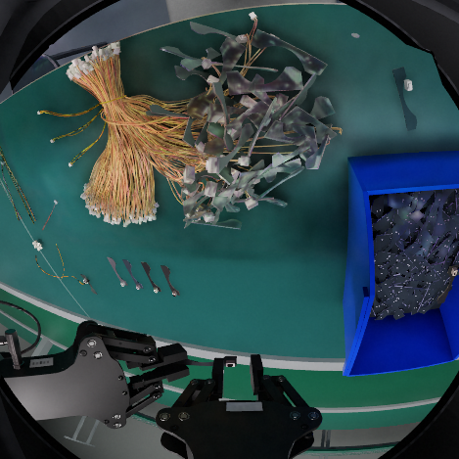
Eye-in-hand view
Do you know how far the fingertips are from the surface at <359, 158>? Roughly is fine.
0.18 meters
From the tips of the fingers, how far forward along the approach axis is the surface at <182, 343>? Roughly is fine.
0.24 meters
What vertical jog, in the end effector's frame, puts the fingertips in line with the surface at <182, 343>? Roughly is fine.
0.15 meters down
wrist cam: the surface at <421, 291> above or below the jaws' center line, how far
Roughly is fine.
0.04 meters up
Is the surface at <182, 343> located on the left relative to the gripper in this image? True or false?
true
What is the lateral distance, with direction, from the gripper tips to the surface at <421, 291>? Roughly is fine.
0.18 meters to the right
